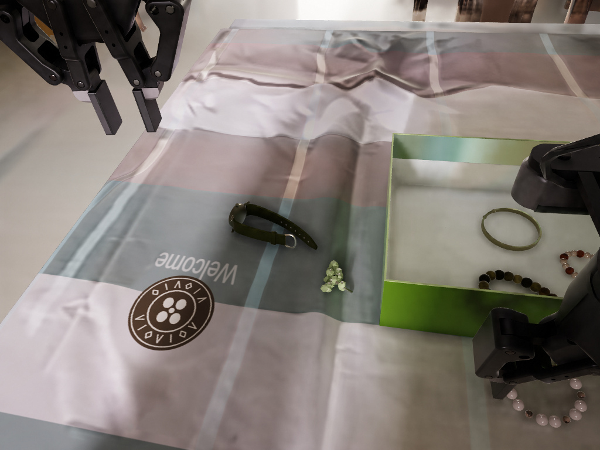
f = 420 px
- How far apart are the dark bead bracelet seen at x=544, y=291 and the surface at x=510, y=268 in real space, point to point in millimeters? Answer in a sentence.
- I'd say 39 millimetres.
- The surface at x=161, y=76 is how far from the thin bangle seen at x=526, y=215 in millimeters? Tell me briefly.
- Close to 399 millimetres.
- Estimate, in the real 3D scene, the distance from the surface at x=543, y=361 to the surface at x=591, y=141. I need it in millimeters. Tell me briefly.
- Approximately 157 millimetres.
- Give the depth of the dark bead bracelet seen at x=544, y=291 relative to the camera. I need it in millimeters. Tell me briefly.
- Close to 397 millimetres.
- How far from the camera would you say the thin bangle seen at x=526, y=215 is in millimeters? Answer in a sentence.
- The depth is 469 millimetres.
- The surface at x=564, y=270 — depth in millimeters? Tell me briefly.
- About 420 millimetres.
